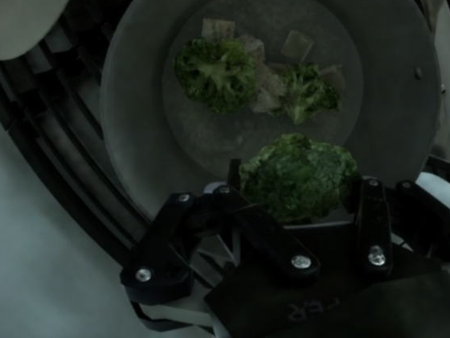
Input: Give me the width of the broccoli floret at [204, 72], please.
Output: 6.0 cm
Input: Which is farther away in this picture, the broccoli floret at [204, 72] or the hob grate at [45, 167]?
Output: the hob grate
Input: Distance, the broccoli floret at [204, 72] to the hob grate at [45, 167]?
Output: 23.5 cm
